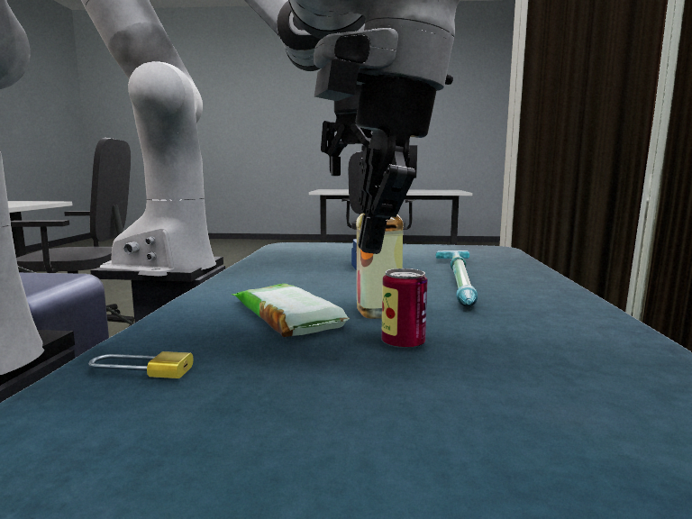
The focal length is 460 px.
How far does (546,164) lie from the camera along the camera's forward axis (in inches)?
59.12

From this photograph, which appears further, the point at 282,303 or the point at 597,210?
the point at 597,210

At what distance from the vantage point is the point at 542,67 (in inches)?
58.30

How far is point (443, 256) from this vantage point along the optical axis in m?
1.074

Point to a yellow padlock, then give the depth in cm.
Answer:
[159,366], 46.2 cm

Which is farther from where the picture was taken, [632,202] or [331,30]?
[632,202]

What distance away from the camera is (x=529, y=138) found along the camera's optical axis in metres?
1.549

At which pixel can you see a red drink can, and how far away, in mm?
(402,285), 527 mm

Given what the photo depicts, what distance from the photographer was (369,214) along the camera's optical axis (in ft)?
1.565

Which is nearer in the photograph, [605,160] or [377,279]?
[377,279]

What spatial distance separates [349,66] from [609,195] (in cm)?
119.3

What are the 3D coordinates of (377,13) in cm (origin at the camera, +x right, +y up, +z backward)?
(2.8, 22.6, -42.6)

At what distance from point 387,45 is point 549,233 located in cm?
127.1

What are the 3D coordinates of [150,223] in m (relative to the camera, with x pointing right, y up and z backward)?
(-0.381, 0.071, -0.903)

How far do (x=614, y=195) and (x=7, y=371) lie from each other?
4.683 ft

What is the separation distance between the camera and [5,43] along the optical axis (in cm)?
47.4

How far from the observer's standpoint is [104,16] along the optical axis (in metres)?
0.823

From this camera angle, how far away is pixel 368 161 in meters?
0.486

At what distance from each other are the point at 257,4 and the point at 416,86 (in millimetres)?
611
